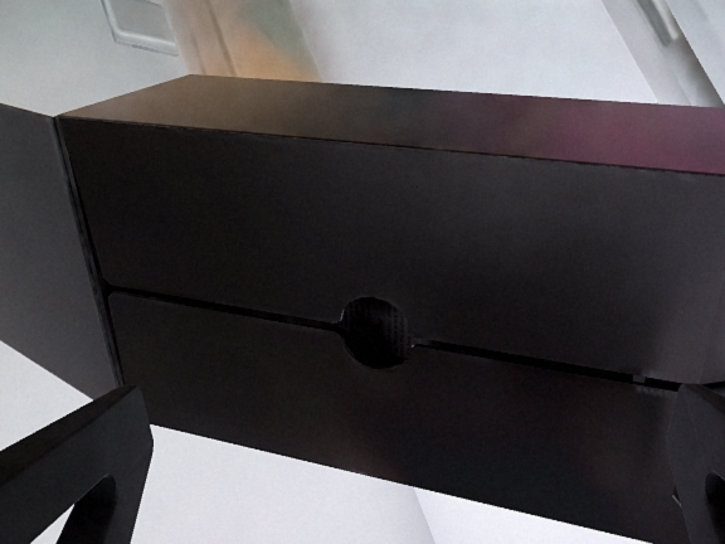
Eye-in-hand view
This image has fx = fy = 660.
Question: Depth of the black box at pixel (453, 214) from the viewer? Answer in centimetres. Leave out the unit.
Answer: 14.5

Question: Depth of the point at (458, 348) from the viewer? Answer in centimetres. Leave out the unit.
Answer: 18.4

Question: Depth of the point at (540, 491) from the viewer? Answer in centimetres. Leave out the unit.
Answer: 17.0

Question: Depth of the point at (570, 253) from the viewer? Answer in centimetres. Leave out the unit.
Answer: 13.9

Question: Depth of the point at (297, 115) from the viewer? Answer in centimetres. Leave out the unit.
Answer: 16.9

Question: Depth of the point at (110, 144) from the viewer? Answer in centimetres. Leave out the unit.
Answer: 17.2

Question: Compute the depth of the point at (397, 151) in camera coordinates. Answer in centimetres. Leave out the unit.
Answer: 14.3

